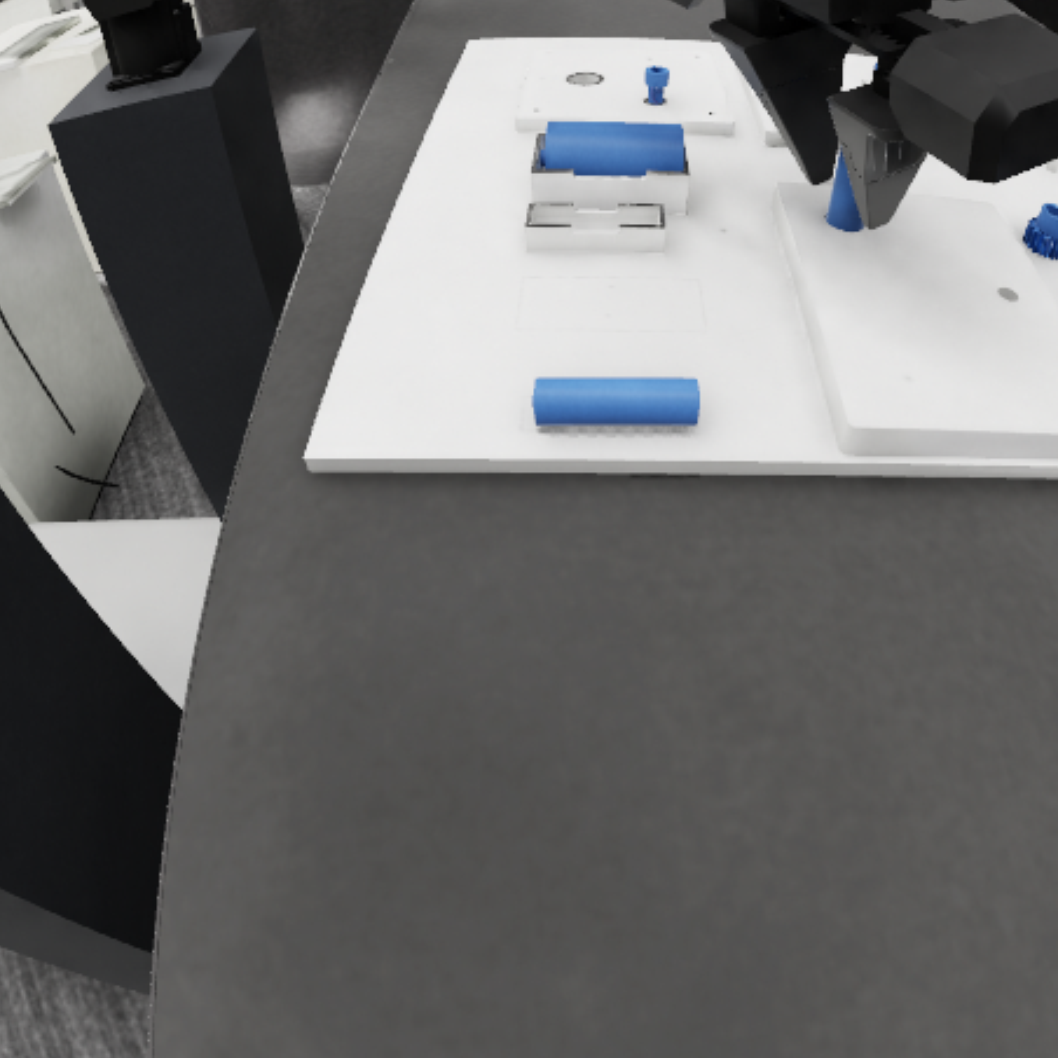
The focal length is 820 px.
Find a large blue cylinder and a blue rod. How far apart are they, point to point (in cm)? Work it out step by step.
Large blue cylinder: pixel (619, 153), depth ≈ 31.9 cm
Blue rod: pixel (623, 410), depth ≈ 24.2 cm
Difference in the image plane ≈ 11.6 cm
Depth difference = 31.9 − 24.2 = 7.7 cm
Straight-line distance = √(difference in the image plane² + depth difference²) = √(11.6² + 7.7²) = 13.9 cm
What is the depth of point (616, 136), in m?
0.32
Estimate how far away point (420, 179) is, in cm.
35.3
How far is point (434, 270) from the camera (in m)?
0.30
